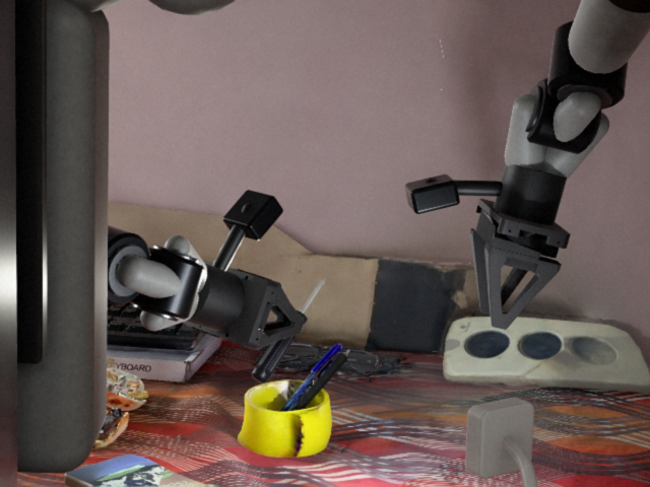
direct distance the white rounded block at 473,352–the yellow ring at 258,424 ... 36 centimeters
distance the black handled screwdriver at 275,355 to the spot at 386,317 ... 37 centimeters
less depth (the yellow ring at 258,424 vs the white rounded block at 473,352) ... the yellow ring
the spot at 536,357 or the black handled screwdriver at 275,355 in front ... the black handled screwdriver at 275,355
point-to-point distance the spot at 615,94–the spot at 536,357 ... 52 centimeters
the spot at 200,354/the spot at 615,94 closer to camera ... the spot at 615,94
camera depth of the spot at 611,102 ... 116 centimeters
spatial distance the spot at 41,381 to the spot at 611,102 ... 57 centimeters
